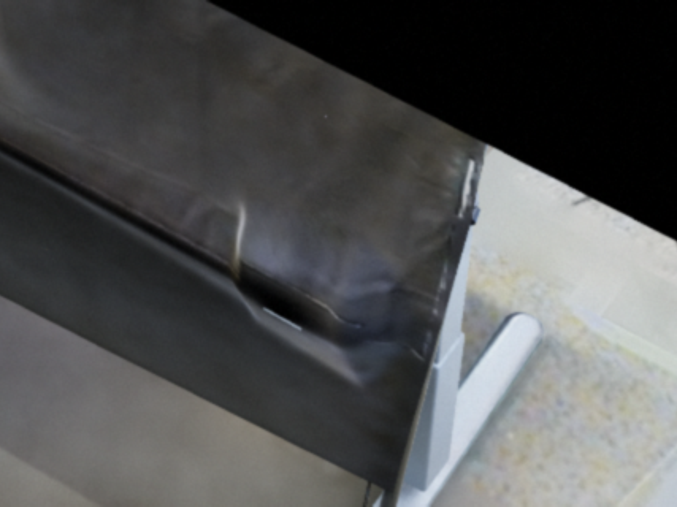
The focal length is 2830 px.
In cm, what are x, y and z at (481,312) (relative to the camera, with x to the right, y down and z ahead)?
(23.9, 10.0, 475.2)

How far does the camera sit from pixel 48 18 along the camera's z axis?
139.23 inches

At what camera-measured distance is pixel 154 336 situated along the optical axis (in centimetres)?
410.5

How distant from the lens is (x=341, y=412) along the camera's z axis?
3.983m

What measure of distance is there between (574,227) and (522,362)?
1.050 feet

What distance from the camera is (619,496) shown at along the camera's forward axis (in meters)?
4.549

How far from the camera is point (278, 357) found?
394.3 cm

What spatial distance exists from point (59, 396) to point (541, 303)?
0.823 m

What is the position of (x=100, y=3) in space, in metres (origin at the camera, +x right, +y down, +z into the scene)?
(-0.290, -0.304, 3.453)

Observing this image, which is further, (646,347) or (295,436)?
(646,347)

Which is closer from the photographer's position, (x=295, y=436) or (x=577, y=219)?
(x=295, y=436)

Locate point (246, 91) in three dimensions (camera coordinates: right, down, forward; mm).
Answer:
(-111, -197, 3433)

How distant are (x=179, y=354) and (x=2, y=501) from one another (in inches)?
21.98

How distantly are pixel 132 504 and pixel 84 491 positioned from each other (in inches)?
3.14

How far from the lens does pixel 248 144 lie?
3.521m

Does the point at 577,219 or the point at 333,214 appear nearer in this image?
the point at 333,214

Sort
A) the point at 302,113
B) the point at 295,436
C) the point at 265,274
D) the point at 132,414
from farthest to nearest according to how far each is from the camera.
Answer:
the point at 132,414 → the point at 295,436 → the point at 265,274 → the point at 302,113

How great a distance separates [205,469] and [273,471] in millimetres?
110

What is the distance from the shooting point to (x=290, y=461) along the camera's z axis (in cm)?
456.6

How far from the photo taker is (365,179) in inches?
135.50

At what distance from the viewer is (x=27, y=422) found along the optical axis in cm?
459.4

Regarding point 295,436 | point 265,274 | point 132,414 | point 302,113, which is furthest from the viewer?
point 132,414

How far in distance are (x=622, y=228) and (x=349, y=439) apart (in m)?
1.000
